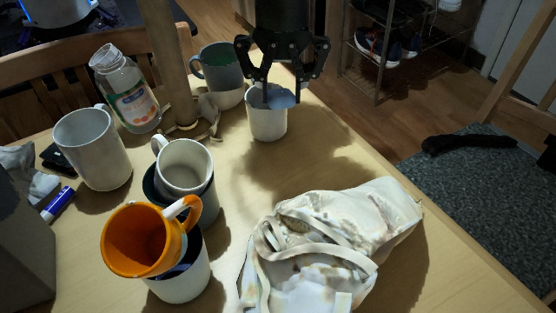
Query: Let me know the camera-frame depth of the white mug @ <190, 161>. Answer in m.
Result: Relative to the camera, the white mug @ <190, 161> sits at a depth of 0.609 m.
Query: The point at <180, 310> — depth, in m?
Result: The camera is separated from the point at <180, 310> by 0.542 m.
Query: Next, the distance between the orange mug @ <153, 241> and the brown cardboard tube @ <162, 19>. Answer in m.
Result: A straight line from the orange mug @ <153, 241> to the brown cardboard tube @ <162, 19> would be 0.332 m long.
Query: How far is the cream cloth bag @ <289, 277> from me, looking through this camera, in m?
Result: The cream cloth bag @ <289, 277> is at a depth of 0.482 m.
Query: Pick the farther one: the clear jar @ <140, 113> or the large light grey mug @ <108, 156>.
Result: Of the clear jar @ <140, 113> and the large light grey mug @ <108, 156>, the one farther from the camera is the clear jar.
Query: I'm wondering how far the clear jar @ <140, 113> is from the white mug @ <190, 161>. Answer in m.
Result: In the real scene, the white mug @ <190, 161> and the clear jar @ <140, 113> are separated by 0.190 m, point to point.
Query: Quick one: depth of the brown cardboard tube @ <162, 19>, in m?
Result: The depth of the brown cardboard tube @ <162, 19> is 0.603 m.
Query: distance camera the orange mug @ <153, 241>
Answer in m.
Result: The estimated depth of the orange mug @ <153, 241> from the camera is 0.527 m.
